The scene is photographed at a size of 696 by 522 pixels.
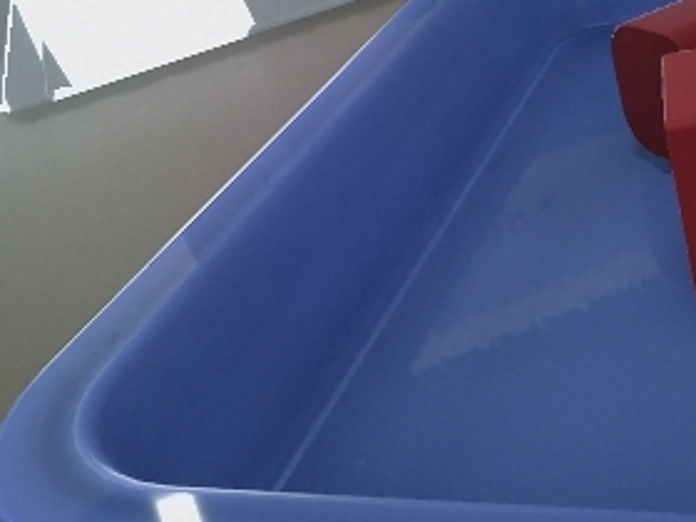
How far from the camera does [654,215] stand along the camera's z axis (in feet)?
0.73

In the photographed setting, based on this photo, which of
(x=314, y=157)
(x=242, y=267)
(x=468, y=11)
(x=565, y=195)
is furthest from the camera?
(x=468, y=11)

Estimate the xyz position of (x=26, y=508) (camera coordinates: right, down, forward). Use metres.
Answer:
(-0.037, 0.029, 0.141)

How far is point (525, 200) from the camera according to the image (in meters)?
0.24

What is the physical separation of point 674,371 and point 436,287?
55 mm

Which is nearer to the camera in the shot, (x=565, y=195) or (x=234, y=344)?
(x=234, y=344)

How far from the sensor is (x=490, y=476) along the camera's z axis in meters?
0.17

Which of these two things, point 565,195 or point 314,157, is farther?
point 565,195

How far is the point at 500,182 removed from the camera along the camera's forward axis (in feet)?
0.84

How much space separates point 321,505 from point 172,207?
185 mm

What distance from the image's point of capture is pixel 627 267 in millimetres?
210

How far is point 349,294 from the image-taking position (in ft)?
0.70

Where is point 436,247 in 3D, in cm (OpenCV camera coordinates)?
(1.7, -0.3, 23.6)

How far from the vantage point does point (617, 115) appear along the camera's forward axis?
0.886ft

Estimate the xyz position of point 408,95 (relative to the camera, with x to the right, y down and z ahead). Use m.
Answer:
(0.013, -0.035, 0.255)

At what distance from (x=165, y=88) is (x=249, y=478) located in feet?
0.83

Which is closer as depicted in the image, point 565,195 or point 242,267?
point 242,267

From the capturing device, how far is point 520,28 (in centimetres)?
31.3

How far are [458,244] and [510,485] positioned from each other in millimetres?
76

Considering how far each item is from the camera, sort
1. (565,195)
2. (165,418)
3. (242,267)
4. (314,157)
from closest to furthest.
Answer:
(165,418), (242,267), (314,157), (565,195)

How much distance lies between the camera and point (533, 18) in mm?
321

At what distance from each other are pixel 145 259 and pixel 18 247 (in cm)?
4.8

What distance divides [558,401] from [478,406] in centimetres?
1.2
